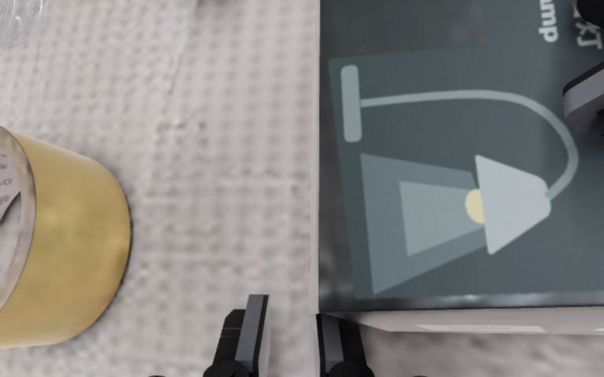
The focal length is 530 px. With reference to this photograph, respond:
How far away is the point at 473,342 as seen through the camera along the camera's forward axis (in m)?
0.182

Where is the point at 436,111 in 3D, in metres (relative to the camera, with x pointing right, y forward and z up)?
(0.033, 0.133, 0.019)

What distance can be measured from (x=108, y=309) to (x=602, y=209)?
20.0 centimetres

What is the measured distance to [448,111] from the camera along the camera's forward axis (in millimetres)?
132

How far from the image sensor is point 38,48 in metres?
0.291

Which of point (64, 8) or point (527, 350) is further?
point (64, 8)

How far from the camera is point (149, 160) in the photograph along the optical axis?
0.813ft

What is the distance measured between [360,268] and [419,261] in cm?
1.4

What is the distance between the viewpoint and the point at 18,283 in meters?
0.187

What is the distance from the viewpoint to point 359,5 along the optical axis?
14.8 cm

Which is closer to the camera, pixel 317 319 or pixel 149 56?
pixel 317 319

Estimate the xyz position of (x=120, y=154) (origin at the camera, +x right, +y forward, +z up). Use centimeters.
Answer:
(-8.6, 25.4, 1.6)

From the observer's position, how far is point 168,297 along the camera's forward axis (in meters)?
0.228

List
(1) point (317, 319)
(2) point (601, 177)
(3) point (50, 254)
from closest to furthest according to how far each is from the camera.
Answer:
(2) point (601, 177)
(1) point (317, 319)
(3) point (50, 254)

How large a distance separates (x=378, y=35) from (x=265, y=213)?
0.326ft

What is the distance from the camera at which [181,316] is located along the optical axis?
0.224m

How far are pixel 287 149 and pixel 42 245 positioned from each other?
3.93 inches

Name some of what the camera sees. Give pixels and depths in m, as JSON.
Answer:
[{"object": "yellow tape roll", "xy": [56, 217], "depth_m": 0.199}]
